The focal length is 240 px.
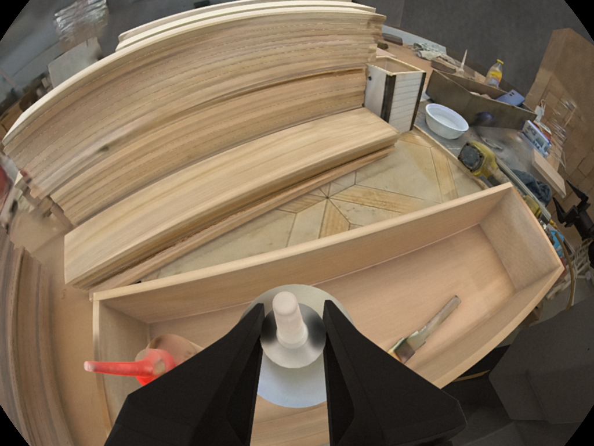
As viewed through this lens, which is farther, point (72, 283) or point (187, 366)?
point (72, 283)

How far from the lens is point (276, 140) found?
34.3 centimetres

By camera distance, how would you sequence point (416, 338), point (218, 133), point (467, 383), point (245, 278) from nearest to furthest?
point (245, 278), point (416, 338), point (218, 133), point (467, 383)

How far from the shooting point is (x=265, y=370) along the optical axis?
101 millimetres

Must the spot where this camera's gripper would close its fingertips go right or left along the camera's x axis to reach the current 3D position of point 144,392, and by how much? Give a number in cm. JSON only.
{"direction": "left", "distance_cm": 3.2}

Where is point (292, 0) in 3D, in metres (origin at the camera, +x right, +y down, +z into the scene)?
(-0.010, -0.511, 0.385)

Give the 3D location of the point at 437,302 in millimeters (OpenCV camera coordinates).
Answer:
(181, 103, 262)

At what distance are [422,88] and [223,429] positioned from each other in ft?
1.791

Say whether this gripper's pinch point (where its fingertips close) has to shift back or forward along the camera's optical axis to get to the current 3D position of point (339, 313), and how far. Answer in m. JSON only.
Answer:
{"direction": "back", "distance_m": 0.020}

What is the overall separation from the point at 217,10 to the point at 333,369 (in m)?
0.570

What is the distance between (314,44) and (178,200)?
0.293m

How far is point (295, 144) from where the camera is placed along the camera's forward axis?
33.8cm

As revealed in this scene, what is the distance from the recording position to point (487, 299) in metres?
0.258

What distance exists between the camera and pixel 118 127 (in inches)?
8.69

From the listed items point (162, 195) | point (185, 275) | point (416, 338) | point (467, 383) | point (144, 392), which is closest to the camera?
point (144, 392)

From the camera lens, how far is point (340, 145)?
338 mm

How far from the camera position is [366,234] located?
20.7 cm

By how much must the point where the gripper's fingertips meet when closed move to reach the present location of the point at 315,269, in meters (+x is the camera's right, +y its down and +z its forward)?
(0.020, 0.005, 0.130)

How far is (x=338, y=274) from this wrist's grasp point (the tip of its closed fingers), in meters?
0.176

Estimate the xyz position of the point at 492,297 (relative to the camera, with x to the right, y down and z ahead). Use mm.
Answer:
(288, 110, 259)

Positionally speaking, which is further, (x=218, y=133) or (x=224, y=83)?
(x=218, y=133)

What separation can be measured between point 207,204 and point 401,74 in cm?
38.2

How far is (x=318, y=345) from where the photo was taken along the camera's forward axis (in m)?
0.089

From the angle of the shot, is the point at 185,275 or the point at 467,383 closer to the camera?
the point at 185,275

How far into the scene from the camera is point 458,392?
0.442 metres

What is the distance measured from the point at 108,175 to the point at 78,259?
123mm

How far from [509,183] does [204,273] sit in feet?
1.347
